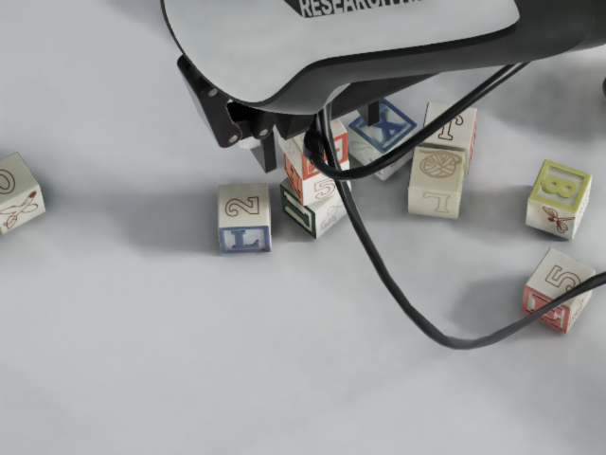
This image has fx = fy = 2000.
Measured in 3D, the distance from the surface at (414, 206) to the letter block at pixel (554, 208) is three inches.
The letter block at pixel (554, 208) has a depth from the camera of forty-six inches.
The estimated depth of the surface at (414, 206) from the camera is forty-seven inches.
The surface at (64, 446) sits forty-five inches from the camera.
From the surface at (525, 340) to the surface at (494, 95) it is seven inches.
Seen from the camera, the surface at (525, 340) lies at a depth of forty-six inches.
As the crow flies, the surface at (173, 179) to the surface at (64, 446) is seven inches.
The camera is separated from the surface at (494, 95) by forty-nine inches.
